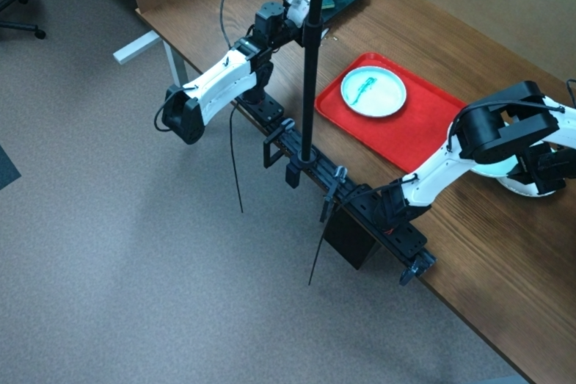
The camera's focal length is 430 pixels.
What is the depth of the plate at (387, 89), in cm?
124.3
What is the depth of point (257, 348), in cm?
161.6
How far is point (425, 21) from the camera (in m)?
1.438
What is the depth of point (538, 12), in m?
1.224
